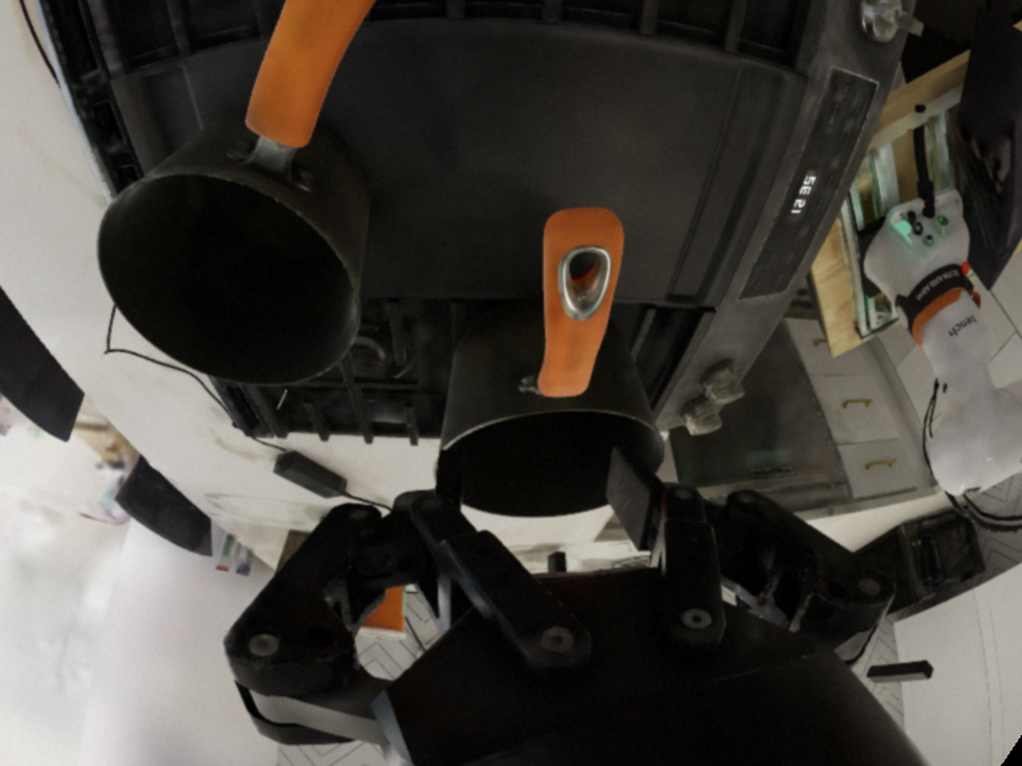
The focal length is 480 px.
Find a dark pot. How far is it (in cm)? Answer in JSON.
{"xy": [531, 405], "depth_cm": 31.1}
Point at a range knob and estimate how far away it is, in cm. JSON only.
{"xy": [868, 35], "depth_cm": 19.2}
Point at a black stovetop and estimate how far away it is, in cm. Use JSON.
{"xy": [794, 59], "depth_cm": 21.1}
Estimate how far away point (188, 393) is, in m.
0.609
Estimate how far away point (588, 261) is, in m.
0.369
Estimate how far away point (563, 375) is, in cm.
22.5
